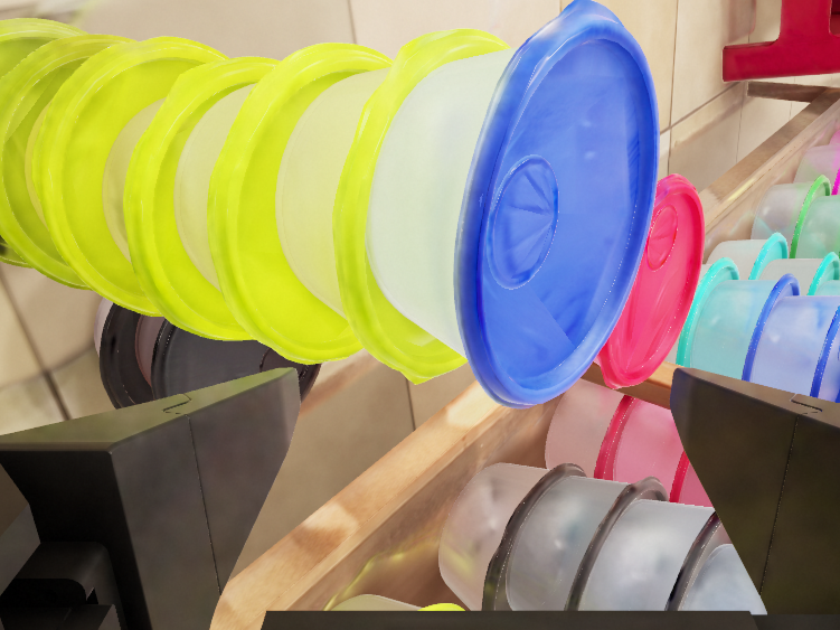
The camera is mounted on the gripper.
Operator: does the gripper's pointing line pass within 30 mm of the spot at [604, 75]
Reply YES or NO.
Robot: NO.
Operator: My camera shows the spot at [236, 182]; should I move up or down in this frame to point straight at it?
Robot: Up.
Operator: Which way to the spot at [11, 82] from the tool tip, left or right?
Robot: Left.
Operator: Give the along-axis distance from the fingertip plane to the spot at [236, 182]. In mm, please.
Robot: ~128 mm.
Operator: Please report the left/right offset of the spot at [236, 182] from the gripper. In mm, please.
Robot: Left by 92 mm.
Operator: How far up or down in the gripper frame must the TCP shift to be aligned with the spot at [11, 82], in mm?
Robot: Up by 38 mm.
